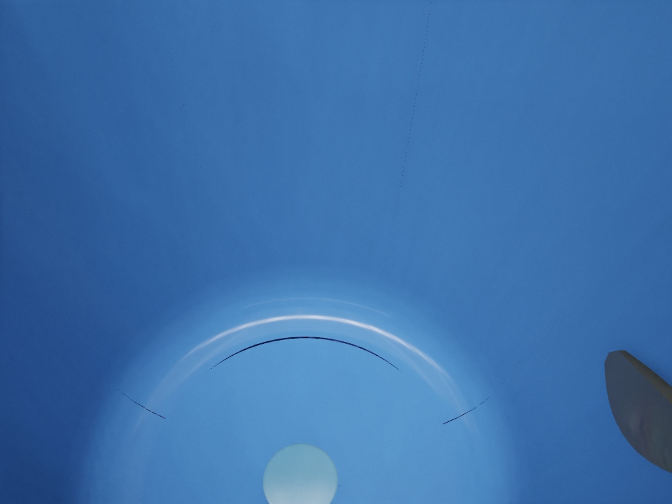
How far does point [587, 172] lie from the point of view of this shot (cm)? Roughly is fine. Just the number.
7
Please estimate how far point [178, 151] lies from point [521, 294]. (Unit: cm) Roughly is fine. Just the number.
4
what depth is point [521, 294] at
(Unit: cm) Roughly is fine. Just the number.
8
